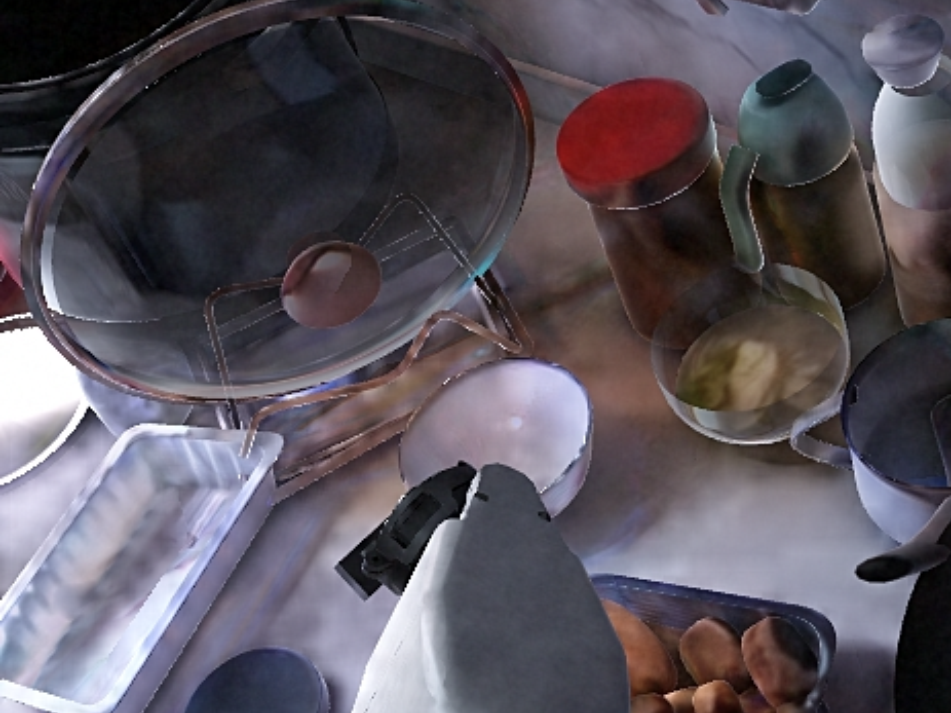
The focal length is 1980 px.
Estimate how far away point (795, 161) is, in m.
1.223
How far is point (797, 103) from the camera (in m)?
1.216
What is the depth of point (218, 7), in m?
1.298
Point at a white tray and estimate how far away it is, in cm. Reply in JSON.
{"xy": [155, 531], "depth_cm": 134.1}
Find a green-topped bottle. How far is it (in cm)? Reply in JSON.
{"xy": [832, 216], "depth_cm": 125.9}
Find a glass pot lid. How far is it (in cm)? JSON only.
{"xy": [218, 245], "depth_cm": 119.3}
